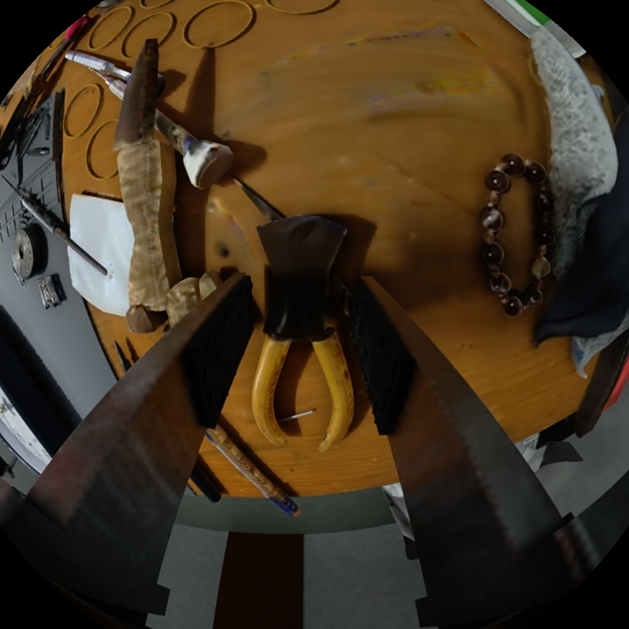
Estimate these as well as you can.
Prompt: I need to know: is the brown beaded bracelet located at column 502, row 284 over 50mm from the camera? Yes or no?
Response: yes

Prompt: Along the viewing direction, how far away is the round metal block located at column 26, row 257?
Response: 81mm

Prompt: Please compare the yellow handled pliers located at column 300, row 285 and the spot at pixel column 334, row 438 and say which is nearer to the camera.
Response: the yellow handled pliers located at column 300, row 285

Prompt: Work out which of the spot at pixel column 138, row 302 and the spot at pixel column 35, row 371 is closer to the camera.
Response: the spot at pixel column 138, row 302

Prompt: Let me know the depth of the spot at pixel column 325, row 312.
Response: 92mm

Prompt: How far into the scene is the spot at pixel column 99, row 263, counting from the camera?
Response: 93mm

